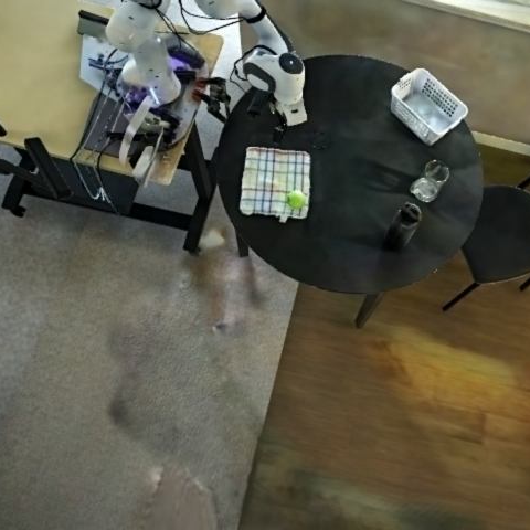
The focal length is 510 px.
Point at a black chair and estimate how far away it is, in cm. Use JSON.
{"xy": [504, 253], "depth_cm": 227.9}
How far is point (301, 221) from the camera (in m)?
1.929
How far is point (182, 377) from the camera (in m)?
2.428
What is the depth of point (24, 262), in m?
2.527
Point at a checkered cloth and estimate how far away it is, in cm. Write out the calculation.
Pixel: (269, 171)
Edge pixels: (241, 182), (309, 188)
Span in pixels = √((309 − 241)² + (188 − 182)²) = 68 px
Real span ≈ 25.7 cm
Depth = focal length × real span / span in pixels = 510 × 25.7 / 68 = 192.8 cm
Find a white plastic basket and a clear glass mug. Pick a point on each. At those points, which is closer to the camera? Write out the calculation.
White plastic basket: pixel (427, 113), depth ≈ 214.9 cm
Clear glass mug: pixel (428, 191), depth ≈ 193.7 cm
Compare the depths: 193.7 < 214.9
Answer: clear glass mug
